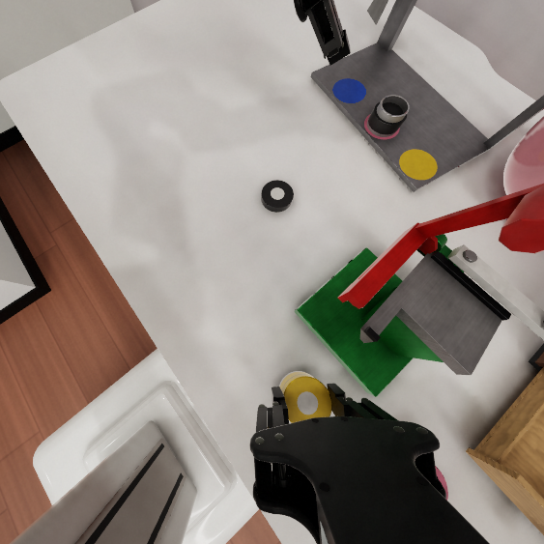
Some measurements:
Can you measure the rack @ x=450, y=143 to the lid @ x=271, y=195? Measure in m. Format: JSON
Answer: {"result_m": 0.234}
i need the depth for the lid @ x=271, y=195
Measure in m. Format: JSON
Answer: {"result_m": 0.255}
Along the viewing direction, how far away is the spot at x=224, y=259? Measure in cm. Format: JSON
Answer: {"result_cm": 23.7}
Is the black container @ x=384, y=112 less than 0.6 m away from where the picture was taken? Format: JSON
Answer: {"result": true}
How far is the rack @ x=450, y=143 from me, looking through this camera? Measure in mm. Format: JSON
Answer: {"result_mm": 308}
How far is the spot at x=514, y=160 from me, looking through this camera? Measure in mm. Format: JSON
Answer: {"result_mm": 266}
